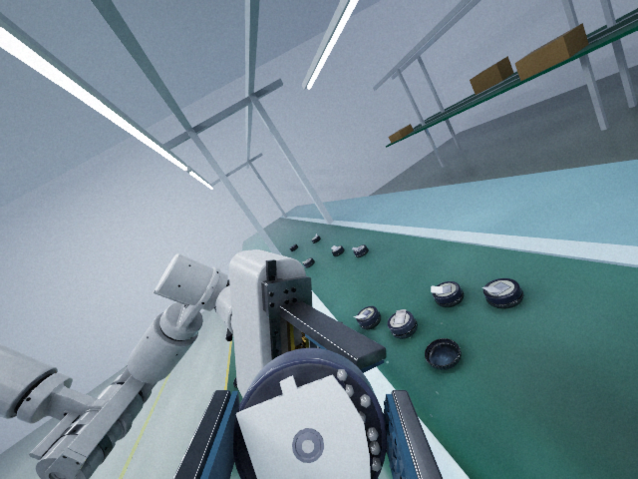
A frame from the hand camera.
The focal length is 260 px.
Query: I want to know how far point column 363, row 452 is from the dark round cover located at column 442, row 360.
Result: 15.4 inches
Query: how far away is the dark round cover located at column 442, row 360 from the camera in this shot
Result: 16.3 inches
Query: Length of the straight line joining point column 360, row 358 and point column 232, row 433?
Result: 2.4 inches
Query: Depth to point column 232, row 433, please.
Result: 3.5 inches
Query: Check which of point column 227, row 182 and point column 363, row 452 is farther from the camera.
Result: point column 227, row 182
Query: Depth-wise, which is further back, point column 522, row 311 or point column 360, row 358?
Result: point column 522, row 311
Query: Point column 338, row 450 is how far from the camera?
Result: 3.4 inches
